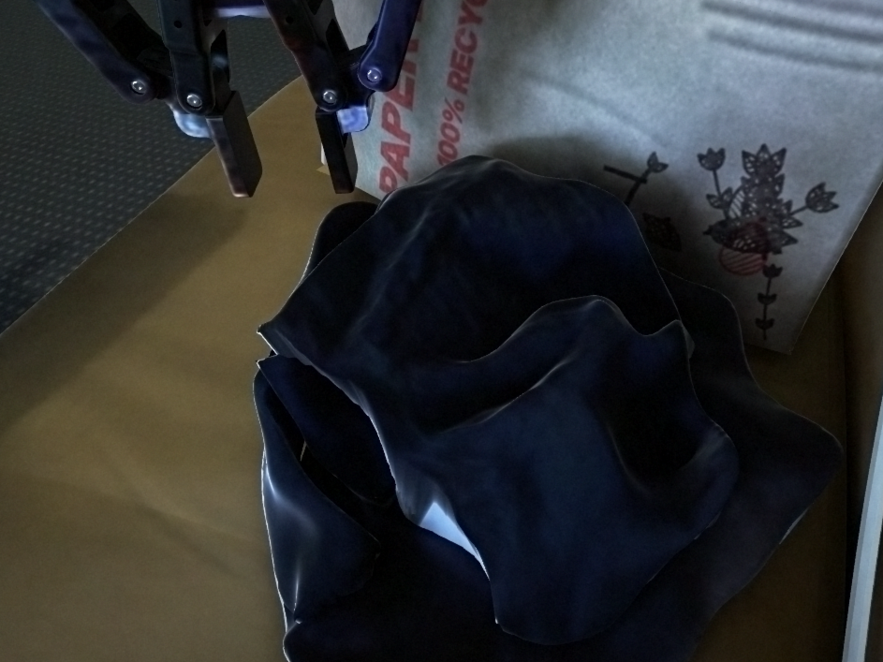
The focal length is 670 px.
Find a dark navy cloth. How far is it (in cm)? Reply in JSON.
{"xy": [579, 379], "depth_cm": 21.5}
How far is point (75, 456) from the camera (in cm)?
31.4
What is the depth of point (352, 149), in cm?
27.2
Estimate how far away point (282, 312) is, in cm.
23.1
